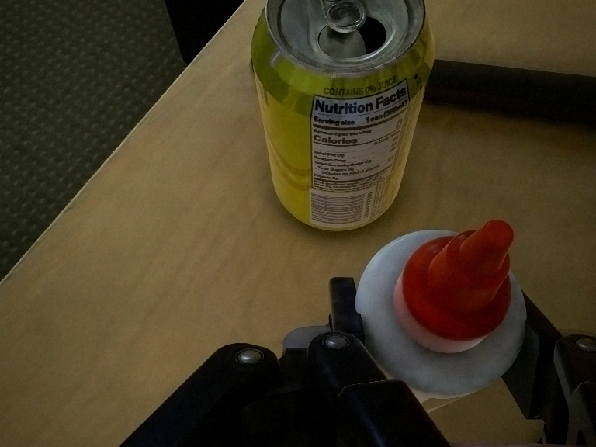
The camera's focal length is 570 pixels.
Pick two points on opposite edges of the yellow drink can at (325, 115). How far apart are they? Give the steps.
True span ≈ 5.9 cm
Edges: (261, 115), (418, 115)
Span in pixels = 418 − 261 = 157 px
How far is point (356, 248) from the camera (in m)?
0.291
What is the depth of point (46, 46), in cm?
131.8
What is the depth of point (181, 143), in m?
0.318
